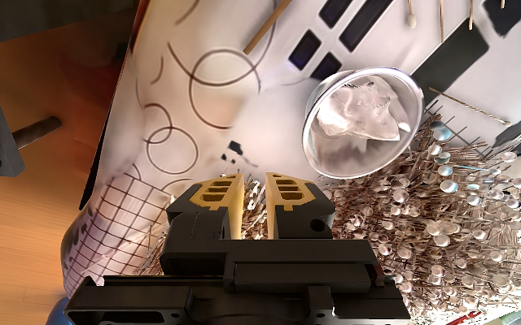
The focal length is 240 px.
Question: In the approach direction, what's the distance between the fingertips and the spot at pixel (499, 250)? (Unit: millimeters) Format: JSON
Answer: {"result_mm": 34}

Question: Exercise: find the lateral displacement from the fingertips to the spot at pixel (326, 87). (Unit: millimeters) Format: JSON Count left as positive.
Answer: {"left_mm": -47}

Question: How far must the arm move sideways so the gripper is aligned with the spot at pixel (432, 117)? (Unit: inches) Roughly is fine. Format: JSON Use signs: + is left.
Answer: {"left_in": -6}

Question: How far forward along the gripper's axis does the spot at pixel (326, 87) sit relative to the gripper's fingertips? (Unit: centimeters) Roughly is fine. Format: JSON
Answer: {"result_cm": 3}

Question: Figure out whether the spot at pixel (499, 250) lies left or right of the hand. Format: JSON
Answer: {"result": "right"}

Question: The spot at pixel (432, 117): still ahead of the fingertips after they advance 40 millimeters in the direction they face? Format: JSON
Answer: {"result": true}

